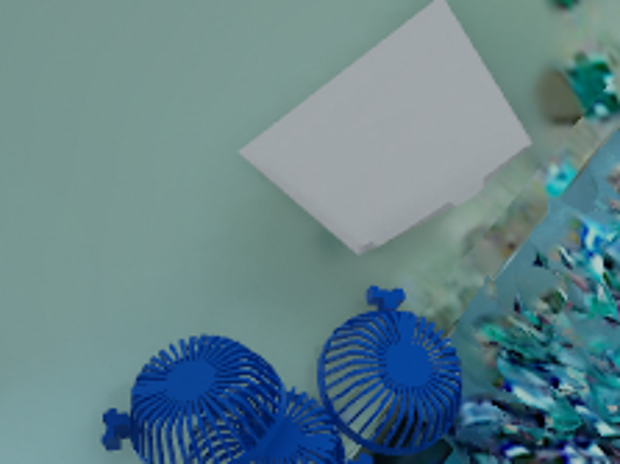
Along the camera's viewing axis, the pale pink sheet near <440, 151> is 1192mm out.
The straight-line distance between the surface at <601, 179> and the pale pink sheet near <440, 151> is 106mm.
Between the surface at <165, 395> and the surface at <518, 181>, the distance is 290mm.
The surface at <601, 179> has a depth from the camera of 1210mm.
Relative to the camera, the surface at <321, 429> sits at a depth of 1045mm.
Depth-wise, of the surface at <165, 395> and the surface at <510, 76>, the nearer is the surface at <165, 395>.
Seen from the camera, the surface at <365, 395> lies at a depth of 1104mm.
